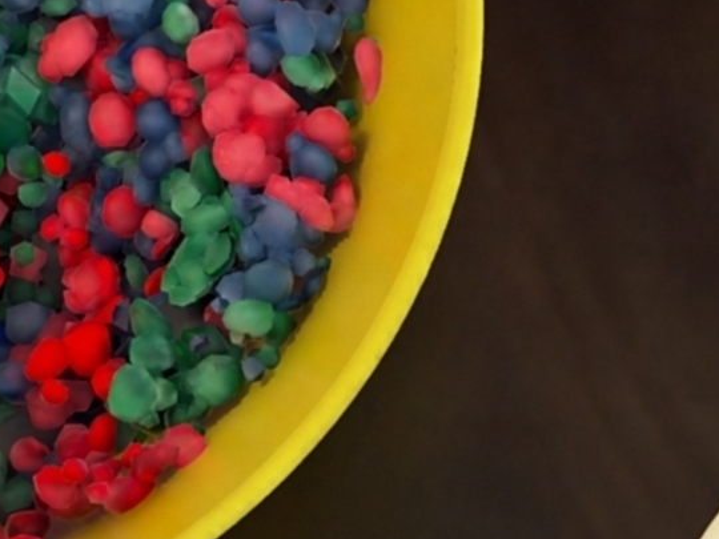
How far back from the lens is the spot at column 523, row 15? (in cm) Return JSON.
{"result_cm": 59.2}
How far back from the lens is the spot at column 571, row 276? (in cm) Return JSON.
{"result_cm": 58.0}
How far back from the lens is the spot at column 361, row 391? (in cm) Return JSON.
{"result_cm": 57.4}
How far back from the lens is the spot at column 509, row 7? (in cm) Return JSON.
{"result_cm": 59.2}
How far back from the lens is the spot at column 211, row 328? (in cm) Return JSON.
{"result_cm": 53.8}
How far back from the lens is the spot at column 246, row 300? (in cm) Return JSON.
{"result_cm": 52.8}
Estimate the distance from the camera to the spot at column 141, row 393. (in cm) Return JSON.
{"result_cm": 52.8}
